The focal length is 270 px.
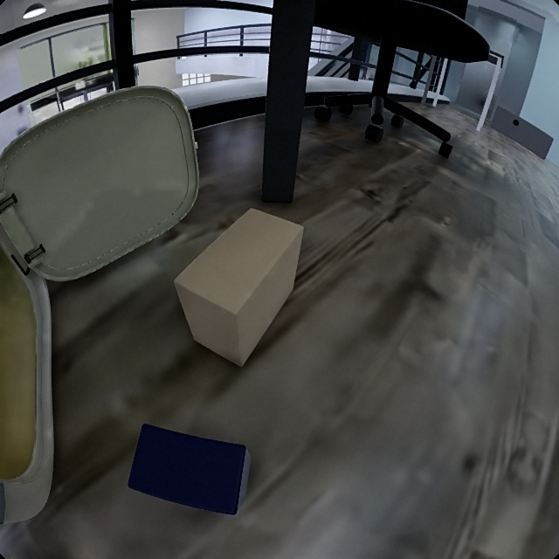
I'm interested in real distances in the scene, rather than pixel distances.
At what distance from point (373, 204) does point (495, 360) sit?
1.074 feet

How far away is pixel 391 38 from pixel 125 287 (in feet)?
3.278

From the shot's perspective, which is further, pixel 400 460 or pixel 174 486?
pixel 400 460

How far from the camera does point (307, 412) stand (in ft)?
0.710

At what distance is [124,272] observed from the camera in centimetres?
30.8

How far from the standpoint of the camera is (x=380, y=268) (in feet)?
1.128

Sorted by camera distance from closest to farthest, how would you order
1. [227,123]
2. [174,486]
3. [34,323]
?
[174,486]
[34,323]
[227,123]

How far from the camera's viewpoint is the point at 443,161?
0.716 m

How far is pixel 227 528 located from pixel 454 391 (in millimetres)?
254

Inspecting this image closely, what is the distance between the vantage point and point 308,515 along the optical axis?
0.154 metres

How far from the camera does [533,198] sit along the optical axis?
69.7 centimetres

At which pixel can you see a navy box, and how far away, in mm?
(153, 473), 106 mm

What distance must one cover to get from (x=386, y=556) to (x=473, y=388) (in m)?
0.198

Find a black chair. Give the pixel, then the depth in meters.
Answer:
(427, 32), 0.387 meters

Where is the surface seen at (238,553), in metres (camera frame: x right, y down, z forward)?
(-0.032, 0.210, 0.128)

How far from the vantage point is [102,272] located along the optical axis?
0.305 meters

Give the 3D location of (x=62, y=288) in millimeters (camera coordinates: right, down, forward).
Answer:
(-292, 12, 280)

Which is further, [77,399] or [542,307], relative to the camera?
[542,307]

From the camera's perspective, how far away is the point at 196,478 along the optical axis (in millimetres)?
108

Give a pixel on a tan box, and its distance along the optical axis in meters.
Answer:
[240, 312], 0.179 meters
